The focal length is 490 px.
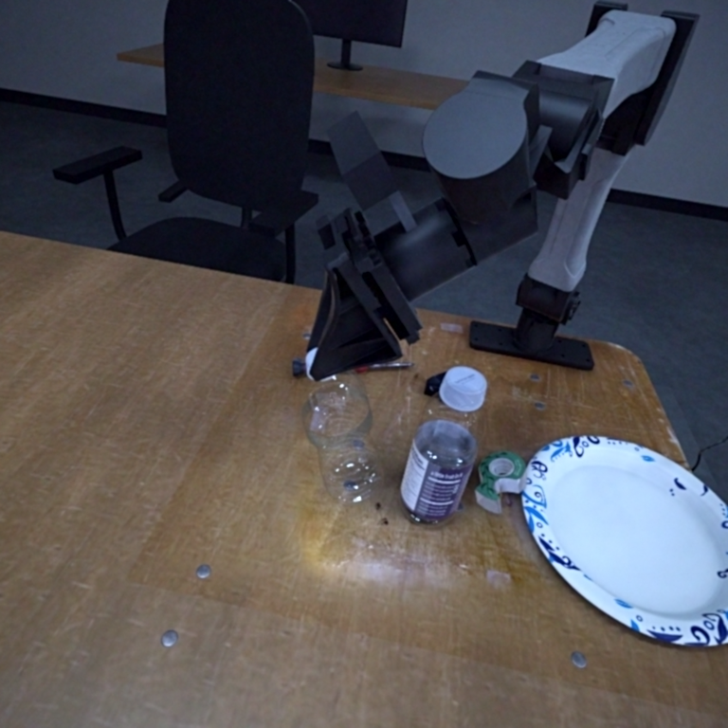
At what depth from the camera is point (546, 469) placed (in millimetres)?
596

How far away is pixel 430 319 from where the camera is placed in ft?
2.803

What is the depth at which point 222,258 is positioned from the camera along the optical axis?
1460 mm

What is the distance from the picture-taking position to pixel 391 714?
401 mm

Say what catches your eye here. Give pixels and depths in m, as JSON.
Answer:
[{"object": "white plate", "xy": [620, 490], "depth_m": 0.604}, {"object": "clear bottle", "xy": [349, 458], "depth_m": 0.469}, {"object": "green tape dispenser", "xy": [491, 492], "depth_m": 0.548}]

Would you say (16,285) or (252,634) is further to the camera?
(16,285)

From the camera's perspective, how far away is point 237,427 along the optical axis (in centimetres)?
62.0

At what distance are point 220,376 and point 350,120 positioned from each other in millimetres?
444

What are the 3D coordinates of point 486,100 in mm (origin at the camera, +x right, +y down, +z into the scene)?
(68, -146, 272)

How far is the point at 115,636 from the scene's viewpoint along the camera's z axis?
0.424 metres

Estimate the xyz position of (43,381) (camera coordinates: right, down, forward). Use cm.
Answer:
(-42.0, 2.3, 64.4)

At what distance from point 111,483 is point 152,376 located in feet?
0.580

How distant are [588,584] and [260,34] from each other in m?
1.450

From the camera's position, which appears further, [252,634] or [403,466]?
[403,466]

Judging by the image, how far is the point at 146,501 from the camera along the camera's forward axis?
526mm

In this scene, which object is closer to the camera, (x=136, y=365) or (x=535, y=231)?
(x=535, y=231)

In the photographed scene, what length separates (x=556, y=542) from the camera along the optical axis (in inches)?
20.46

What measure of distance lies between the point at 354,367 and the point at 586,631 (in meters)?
0.343
